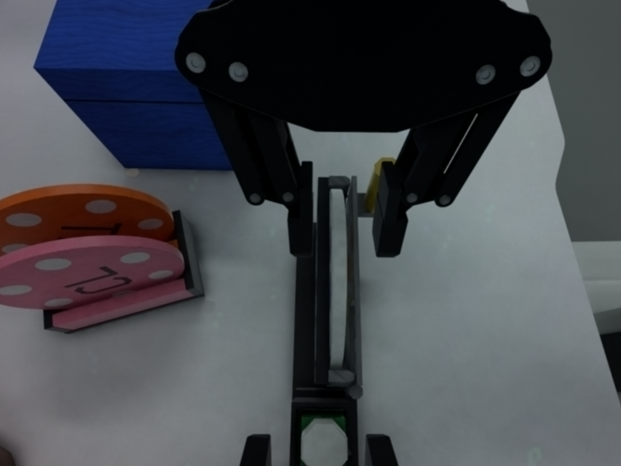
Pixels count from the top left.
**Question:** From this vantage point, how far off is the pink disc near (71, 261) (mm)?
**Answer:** 192 millimeters

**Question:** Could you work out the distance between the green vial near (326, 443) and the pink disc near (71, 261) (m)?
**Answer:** 0.154 meters

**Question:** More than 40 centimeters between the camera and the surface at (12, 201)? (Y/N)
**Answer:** N

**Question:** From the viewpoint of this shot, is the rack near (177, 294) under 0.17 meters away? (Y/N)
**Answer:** N

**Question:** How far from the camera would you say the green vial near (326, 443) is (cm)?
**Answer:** 15.2 centimeters

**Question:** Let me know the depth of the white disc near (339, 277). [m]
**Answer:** 0.167 meters

